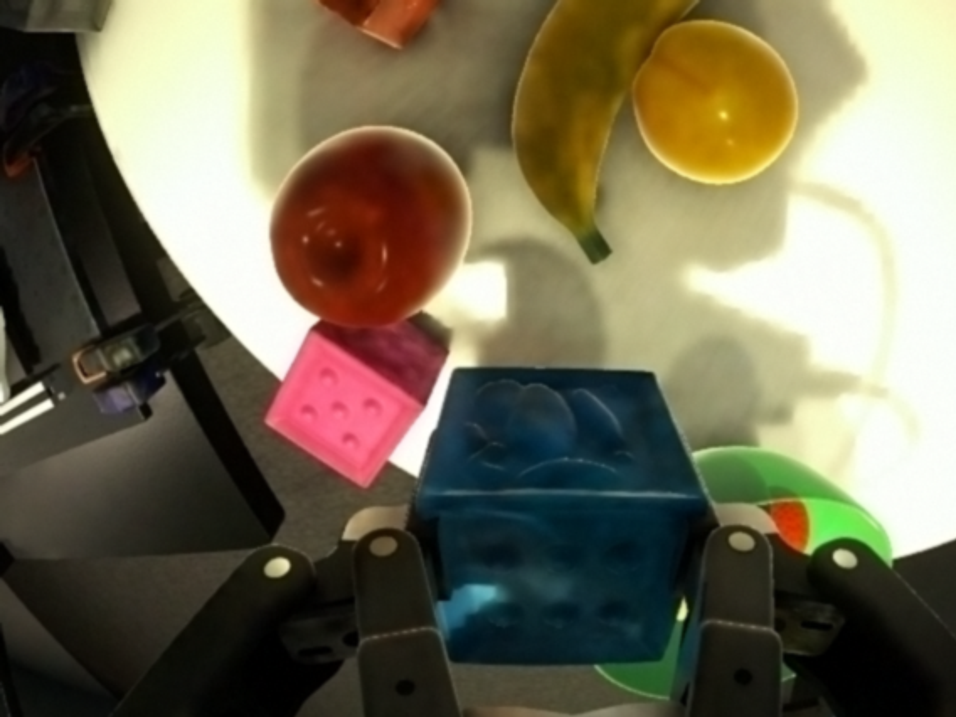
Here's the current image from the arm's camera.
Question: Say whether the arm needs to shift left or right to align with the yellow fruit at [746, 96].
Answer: right

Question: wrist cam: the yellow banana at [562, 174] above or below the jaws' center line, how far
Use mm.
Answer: Go 60 mm up.

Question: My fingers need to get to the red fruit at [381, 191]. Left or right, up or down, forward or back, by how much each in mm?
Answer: Should be 51 mm to the left, 59 mm up and 48 mm forward.

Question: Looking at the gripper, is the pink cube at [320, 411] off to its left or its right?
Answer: The answer is left.

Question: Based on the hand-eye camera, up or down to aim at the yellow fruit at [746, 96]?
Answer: Go up.

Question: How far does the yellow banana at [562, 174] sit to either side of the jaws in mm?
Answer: Approximately 4 mm to the right.

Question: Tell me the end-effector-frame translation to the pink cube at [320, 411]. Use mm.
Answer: The TCP reaches the pink cube at [320, 411] after a tool-frame translation of 94 mm to the left, 28 mm down and 68 mm forward.

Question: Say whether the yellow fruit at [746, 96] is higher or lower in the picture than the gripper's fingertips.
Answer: In the picture, the yellow fruit at [746, 96] appears higher than the gripper's fingertips.

